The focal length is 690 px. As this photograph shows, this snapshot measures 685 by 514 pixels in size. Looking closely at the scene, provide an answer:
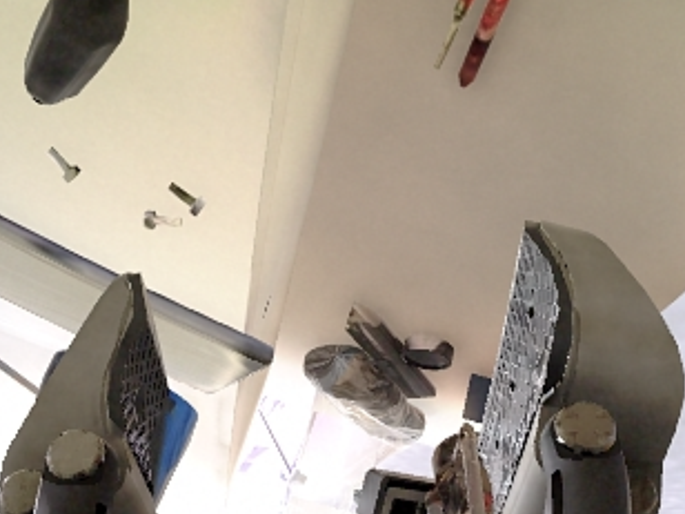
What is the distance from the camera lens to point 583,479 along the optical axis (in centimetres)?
7.3

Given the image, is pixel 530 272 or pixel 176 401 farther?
pixel 176 401

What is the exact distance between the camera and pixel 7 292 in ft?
0.993

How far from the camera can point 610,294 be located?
3.50 inches

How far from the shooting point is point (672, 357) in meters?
0.084

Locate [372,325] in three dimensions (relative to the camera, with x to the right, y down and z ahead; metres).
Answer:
(0.024, 0.055, 0.556)

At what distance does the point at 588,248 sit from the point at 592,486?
0.037 metres

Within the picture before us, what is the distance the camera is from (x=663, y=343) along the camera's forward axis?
84mm

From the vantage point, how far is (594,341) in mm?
86

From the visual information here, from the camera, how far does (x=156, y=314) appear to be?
269 millimetres

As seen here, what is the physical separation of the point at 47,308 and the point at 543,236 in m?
0.264

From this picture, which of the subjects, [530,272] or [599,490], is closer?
[599,490]

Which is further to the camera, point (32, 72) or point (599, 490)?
point (32, 72)

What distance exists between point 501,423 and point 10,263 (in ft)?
0.745

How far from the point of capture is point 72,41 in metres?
0.135

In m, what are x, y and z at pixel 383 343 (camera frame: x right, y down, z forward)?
(0.034, 0.073, 0.578)
